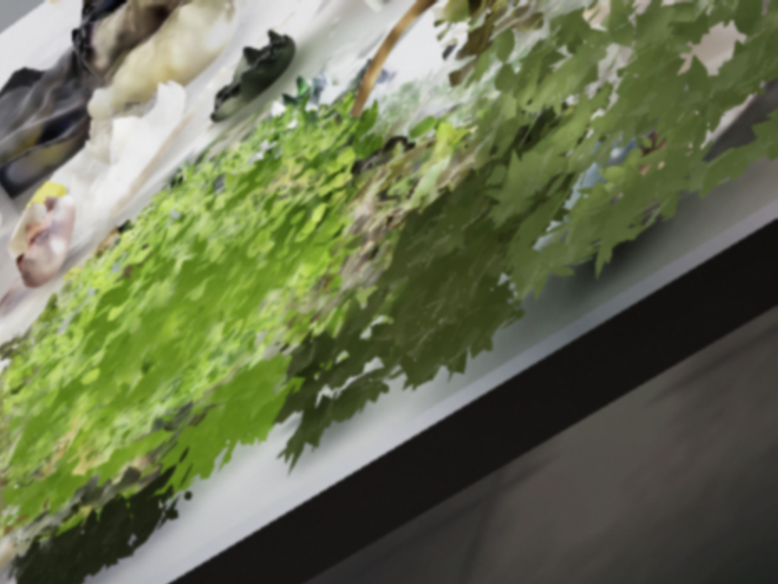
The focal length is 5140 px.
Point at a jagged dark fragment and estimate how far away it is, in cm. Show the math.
Pixel: (260, 71)
Opposite edges: (211, 113), (288, 35)
Size in the image = sqrt((288 - 211)**2 + (113 - 35)**2) = 110 px
Physical size ~ 4.9 cm
Depth = focal length * physical size / size in the image = 5140 * 4.9 / 110 = 229.0 cm
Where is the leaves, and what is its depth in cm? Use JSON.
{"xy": [658, 37], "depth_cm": 182.6}
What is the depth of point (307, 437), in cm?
190.1
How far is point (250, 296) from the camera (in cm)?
201.9
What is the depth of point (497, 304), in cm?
184.2
